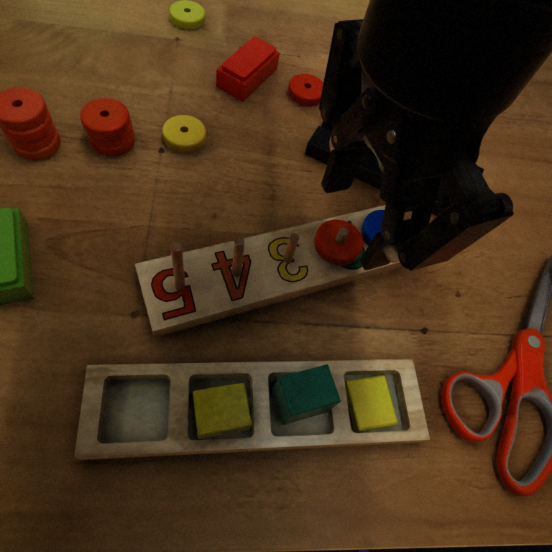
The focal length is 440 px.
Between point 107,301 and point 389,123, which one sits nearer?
point 389,123

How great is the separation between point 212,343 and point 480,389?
0.191 meters

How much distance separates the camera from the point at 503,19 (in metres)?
0.141

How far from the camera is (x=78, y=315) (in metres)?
0.298

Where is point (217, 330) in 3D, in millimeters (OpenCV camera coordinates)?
(-41, 38, 307)

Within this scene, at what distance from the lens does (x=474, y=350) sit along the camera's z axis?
12.98 inches

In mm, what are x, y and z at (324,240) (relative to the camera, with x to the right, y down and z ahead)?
(36, -27, 328)

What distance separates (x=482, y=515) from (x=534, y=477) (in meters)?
0.042

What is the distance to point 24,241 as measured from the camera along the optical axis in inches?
11.94

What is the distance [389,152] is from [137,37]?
0.347 m

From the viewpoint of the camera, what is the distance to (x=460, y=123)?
0.586 feet

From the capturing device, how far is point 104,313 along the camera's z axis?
30.2 cm

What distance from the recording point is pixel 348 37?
0.237 meters

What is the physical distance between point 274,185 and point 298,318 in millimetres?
122

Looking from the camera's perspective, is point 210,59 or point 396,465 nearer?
point 396,465

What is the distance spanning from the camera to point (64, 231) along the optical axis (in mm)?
327

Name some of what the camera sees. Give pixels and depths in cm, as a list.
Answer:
- red brick [233,80]: 40.3 cm
- yellow block [226,419]: 26.1 cm
- red disc [353,244]: 33.1 cm
- orange scissors [528,338]: 32.7 cm
- yellow disc [178,13]: 45.0 cm

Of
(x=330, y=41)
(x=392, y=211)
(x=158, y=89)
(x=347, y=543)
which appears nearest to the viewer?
(x=392, y=211)
